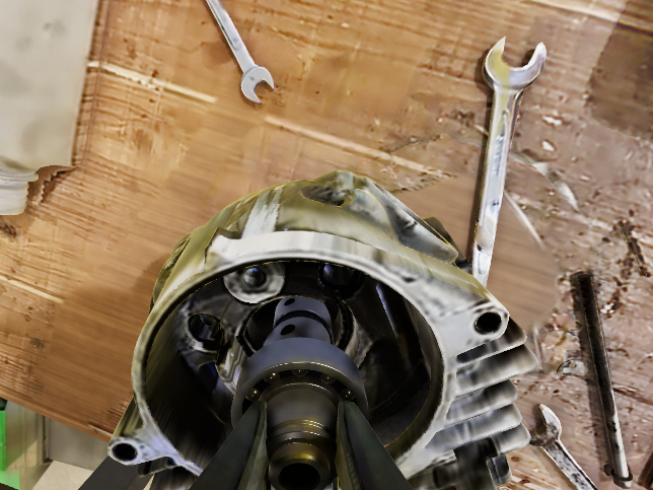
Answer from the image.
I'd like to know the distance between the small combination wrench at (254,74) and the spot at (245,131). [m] around 0.033m
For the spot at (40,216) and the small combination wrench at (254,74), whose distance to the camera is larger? the spot at (40,216)
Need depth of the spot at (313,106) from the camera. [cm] around 21.8cm
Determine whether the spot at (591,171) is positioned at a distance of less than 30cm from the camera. yes
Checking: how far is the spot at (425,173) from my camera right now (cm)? around 22.1cm
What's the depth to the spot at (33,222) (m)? around 0.254m
